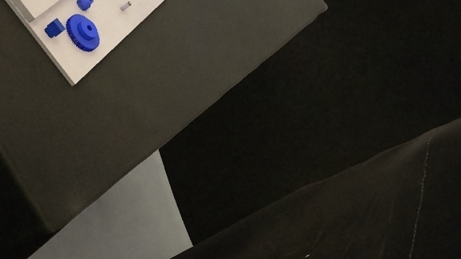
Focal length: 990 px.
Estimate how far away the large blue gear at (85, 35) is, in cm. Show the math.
Real size ≈ 6.2 cm
Edges: (69, 17), (95, 47)
Size in the image = √((95 - 69)² + (47 - 17)²) = 40 px
Depth = focal length × real size / size in the image = 990 × 6.2 / 40 = 153.4 cm
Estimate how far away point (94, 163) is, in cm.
139.8
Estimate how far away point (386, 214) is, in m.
1.966
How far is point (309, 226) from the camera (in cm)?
217.8
